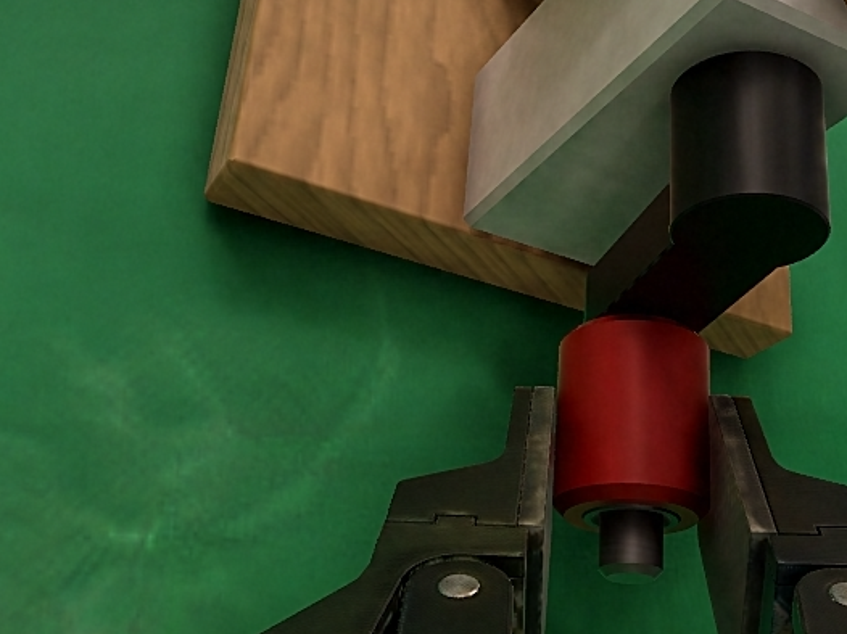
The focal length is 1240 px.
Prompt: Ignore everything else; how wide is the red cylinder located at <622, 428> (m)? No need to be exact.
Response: 0.02 m

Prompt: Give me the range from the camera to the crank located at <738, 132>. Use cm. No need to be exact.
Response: 14 cm

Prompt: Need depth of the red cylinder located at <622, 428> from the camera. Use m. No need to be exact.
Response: 0.15 m

